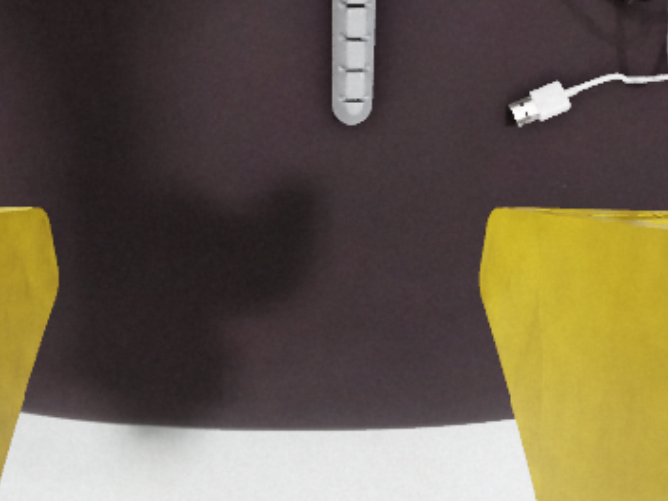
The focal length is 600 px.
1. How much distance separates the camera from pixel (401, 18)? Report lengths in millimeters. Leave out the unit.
256
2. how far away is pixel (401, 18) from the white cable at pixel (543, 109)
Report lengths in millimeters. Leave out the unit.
85
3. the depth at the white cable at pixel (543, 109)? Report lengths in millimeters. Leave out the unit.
279
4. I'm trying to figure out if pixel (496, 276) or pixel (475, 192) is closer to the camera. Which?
pixel (496, 276)
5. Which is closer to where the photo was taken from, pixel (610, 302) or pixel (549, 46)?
pixel (610, 302)
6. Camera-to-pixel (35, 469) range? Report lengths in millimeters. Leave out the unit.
408
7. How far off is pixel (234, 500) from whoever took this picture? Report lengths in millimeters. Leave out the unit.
421
